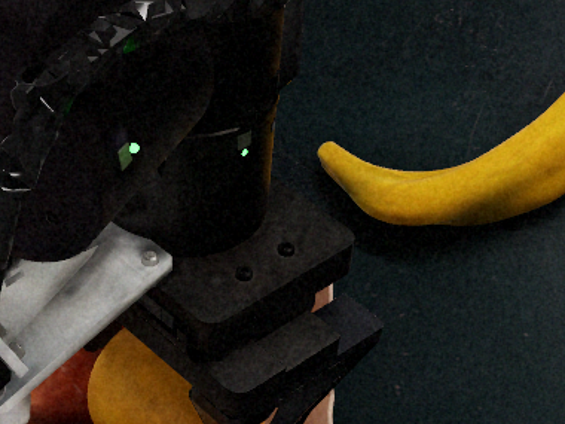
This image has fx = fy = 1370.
[request] What depth does the camera see pixel 238,353 at, in cm? Round it. Number only.
[reply] 42
[request] How far is pixel 269,23 from pixel 411,320, in cm? Round it. Number only.
[reply] 22
[request] Depth to pixel 5,302, please. [cm] Round it. Number only.
[reply] 40
